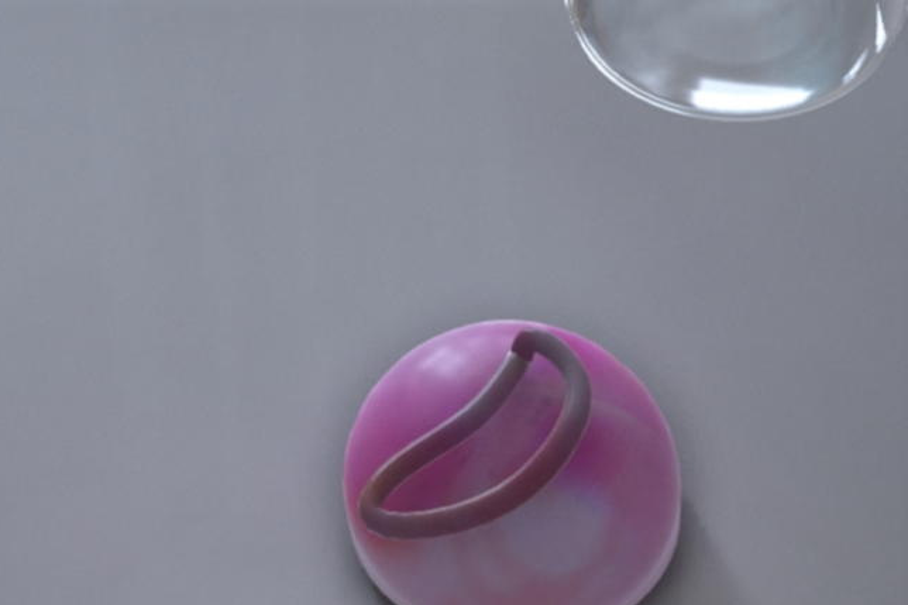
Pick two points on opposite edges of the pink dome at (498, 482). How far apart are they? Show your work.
True size ~ 4.7 cm
Edges: (342, 482), (681, 482)
Size in pixels = 681 - 342 = 339 px
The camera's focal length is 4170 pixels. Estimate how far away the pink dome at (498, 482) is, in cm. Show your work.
Distance from the camera = focal length * true size / size in pixels = 4170 * 4.7 / 339 = 57.8 cm
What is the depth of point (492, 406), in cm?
56.3
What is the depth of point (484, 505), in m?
0.552
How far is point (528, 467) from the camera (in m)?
0.553
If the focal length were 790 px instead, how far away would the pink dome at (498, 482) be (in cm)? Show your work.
Distance from the camera = focal length * true size / size in pixels = 790 * 4.7 / 339 = 11.0 cm
